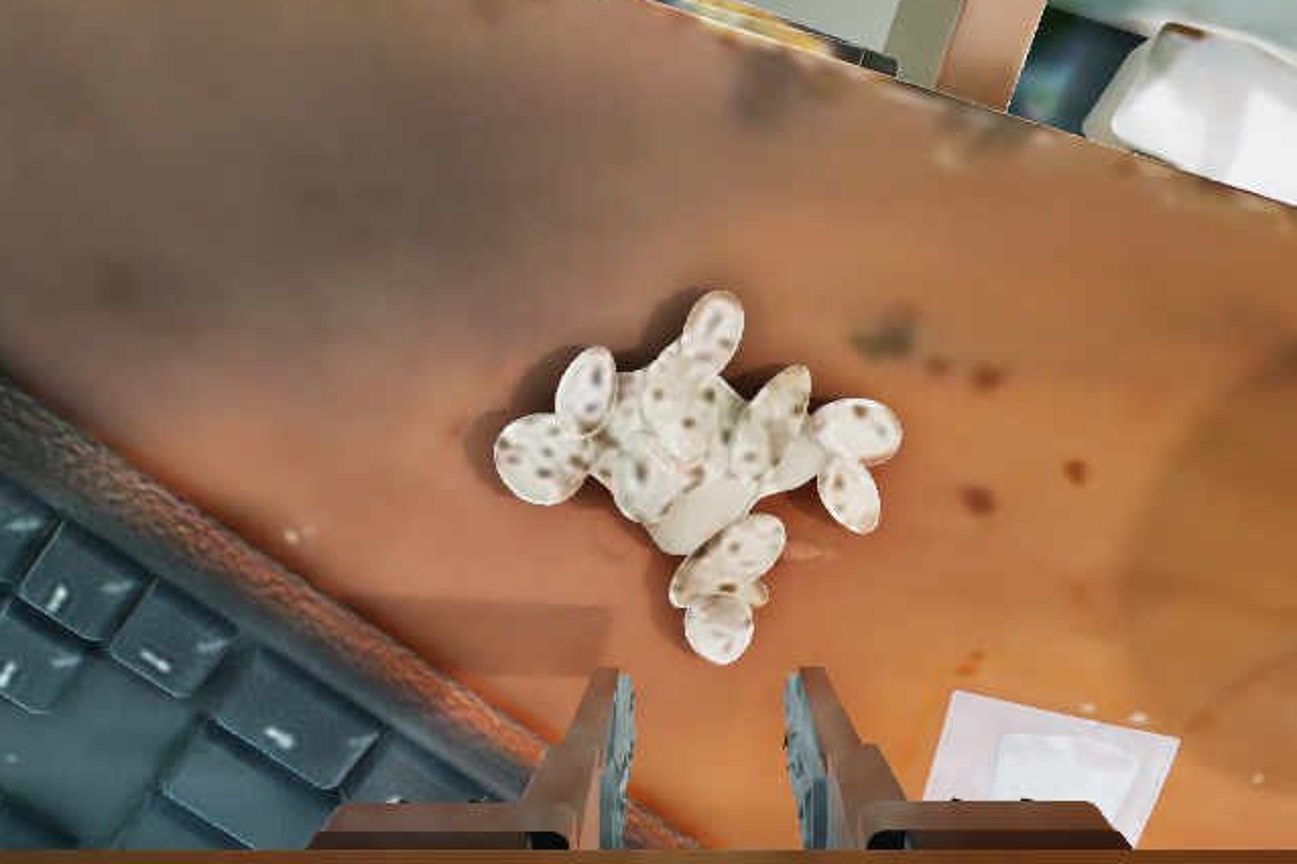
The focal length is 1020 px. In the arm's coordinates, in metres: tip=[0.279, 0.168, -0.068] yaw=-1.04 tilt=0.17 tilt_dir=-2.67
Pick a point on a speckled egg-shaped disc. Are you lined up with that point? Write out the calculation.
Speckled egg-shaped disc: at (714, 635)
Where the gripper would land: (708, 641)
Error right in the image ≈ 0.002 m
Error up in the image ≈ 0.001 m
Image right, in the arm's axes = (cos(yaw), sin(yaw)) = (cos(-1.04), sin(-1.04)) = (0.506, -0.862)
Image up, in the arm's axes = (-sin(yaw), cos(yaw)) = (0.862, 0.506)
Move = error right × image right + error up × image up = 0.002 × (0.506, -0.862) + 0.001 × (0.862, 0.506) = (0.002, -0.001) m
Goal = tip + move = (0.279, 0.168) + (0.002, -0.001) = (0.281, 0.167) m
Length of the move = √(0.002² + (-0.001)²) = 0.002 m
Lined up (within 0.02 m)? 0.002 < 0.02, so yes
